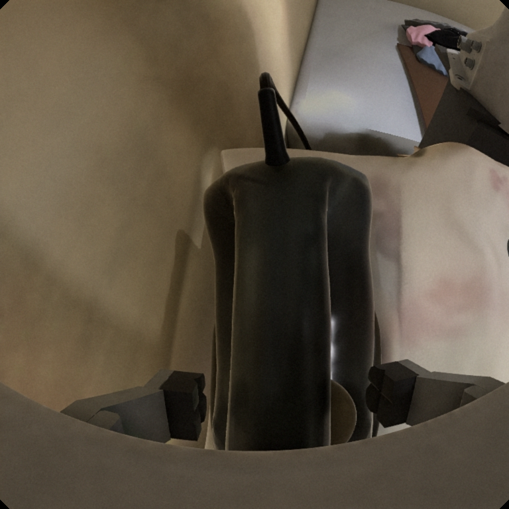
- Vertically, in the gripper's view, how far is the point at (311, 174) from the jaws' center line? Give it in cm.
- 8.3 centimetres up
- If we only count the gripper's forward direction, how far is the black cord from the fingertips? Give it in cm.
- 1.9 centimetres
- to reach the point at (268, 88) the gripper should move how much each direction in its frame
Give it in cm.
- 0.5 centimetres left, then 12.9 centimetres up, then 1.8 centimetres forward
